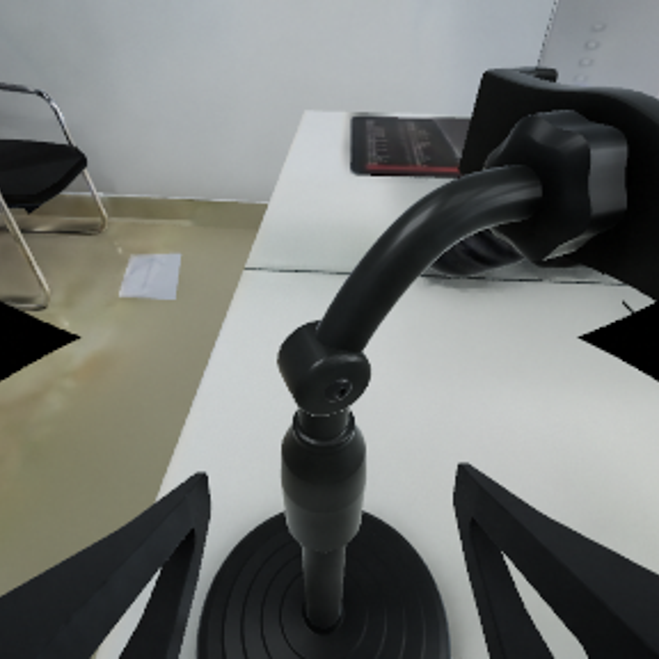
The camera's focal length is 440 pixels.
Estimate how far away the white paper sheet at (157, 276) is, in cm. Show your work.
Real span: about 21.4 cm
Opposite edges: (123, 276), (177, 276)
Apparent span = 177 - 123 = 54 px
Distance = focal length * real span / apparent span = 440 * 21.4 / 54 = 174.4 cm
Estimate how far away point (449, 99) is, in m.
1.630
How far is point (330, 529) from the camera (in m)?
0.117
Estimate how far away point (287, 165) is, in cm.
65.9
